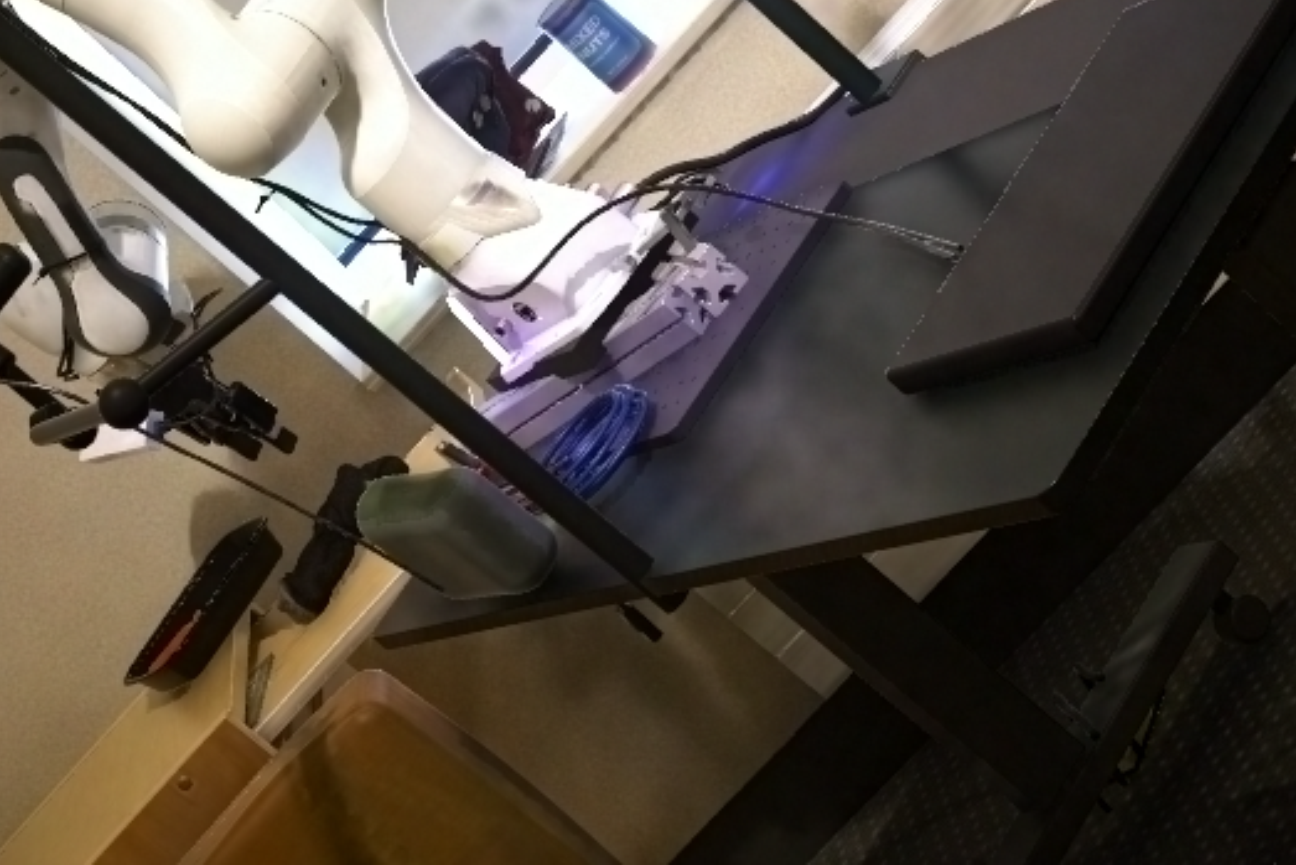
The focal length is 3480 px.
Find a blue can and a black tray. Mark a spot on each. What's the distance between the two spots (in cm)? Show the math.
Blue can: at (576, 30), depth ≈ 381.0 cm
Black tray: at (244, 568), depth ≈ 374.8 cm
Gap across the image ≈ 68.4 cm
Depth gap = 381.0 - 374.8 = 6.2 cm
Straight-line distance = sqrt(gap across the image^2 + depth gap^2) = sqrt(68.4^2 + 6.2^2) = 68.7 cm
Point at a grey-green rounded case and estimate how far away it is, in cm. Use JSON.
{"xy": [459, 521], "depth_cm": 284.2}
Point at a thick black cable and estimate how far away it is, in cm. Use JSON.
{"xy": [682, 169], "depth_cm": 314.8}
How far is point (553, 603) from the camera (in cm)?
283.8
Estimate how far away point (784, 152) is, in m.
3.23
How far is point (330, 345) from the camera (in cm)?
392.3
